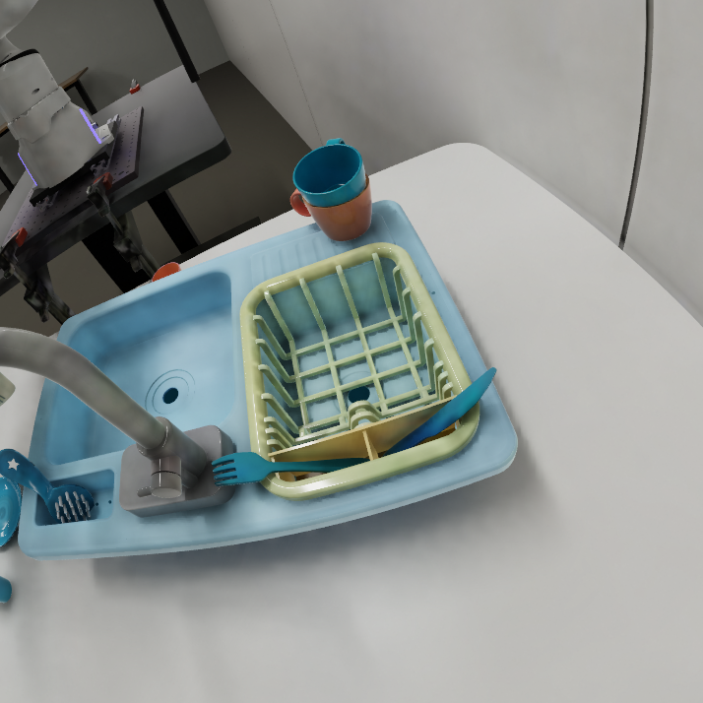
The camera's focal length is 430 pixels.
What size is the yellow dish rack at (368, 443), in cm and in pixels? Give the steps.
Physical size ≈ 14.0 cm
Edge pixels: (247, 404), (450, 337)
Size in the image = √((450 − 247)² + (404 − 337)²) = 214 px
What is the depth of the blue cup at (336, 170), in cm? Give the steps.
Physical size ≈ 5.6 cm
Edge pixels: (302, 194), (361, 155)
Size in the image = √((361 − 302)² + (194 − 155)²) = 71 px
Depth = focal length × physical size / size in the image = 430 × 5.6 / 71 = 33.9 cm
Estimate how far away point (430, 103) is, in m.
0.677
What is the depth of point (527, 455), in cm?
30.0
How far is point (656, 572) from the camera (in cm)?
20.3
